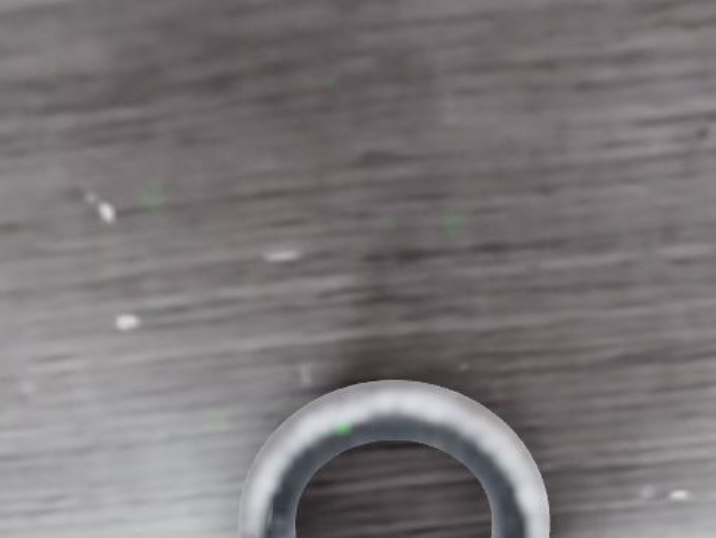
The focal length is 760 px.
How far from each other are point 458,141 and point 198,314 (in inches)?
1.54

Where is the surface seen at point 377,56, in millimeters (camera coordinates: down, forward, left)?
(-24, 88, -2)

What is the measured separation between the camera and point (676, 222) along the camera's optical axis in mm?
94

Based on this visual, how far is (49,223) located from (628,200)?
0.233 feet

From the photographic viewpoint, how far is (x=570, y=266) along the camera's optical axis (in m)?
0.096

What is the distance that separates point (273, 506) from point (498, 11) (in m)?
0.059

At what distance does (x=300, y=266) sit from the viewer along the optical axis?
95mm

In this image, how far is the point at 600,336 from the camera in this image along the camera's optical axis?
9.9 centimetres

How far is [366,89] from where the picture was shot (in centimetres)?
8.9

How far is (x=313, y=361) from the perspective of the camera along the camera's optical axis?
9.9 cm

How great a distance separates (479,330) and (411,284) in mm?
11

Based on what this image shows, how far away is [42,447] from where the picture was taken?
0.336 ft

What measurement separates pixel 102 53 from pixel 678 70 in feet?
0.219

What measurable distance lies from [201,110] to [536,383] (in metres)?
0.055

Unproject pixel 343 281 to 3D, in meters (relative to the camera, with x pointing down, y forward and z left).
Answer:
(0.002, 0.096, 0.002)

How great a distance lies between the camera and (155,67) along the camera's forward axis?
0.088 metres

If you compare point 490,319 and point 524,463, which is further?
point 490,319

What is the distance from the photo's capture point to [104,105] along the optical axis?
0.089 metres

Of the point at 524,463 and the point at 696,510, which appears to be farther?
the point at 696,510

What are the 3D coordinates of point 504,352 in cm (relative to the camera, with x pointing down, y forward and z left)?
(1.1, 9.9, -1.9)
